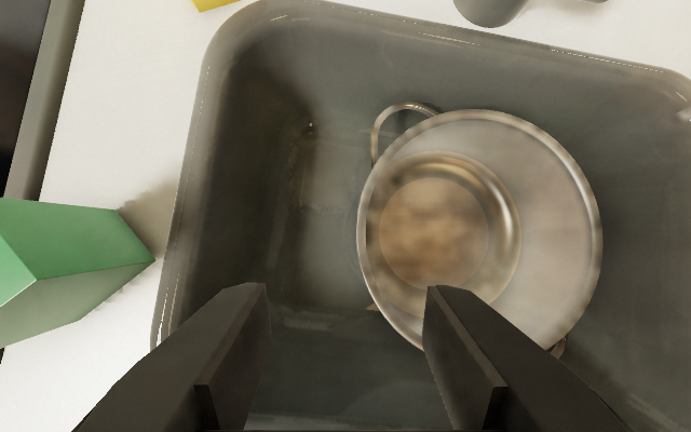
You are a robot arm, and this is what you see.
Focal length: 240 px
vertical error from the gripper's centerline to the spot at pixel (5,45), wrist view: 87 millimetres up.
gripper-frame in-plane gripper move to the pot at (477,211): 93 millimetres right, 2 millimetres up.
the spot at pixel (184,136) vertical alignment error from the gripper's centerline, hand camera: 53 millimetres up.
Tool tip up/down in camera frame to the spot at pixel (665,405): Down.
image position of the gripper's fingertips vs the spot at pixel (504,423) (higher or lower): Higher.
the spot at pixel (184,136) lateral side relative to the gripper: Left.
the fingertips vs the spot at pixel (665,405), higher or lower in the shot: Higher.
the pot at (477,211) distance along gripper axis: 95 millimetres.
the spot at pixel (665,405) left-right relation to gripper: Right.
